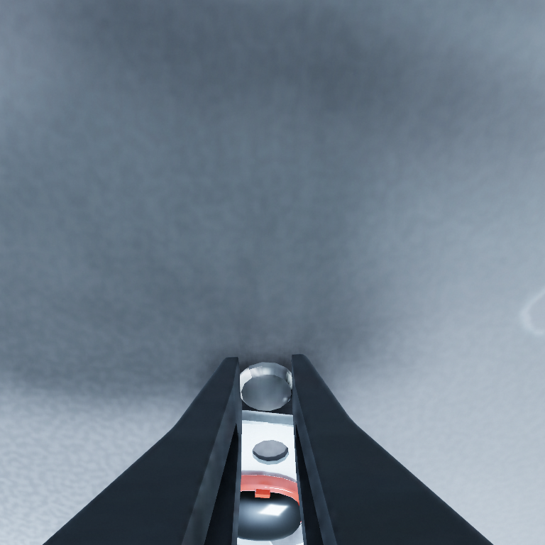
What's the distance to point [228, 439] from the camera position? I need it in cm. approximately 9.0 cm
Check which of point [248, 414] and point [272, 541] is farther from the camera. point [272, 541]
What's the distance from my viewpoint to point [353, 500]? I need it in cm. approximately 6.0 cm
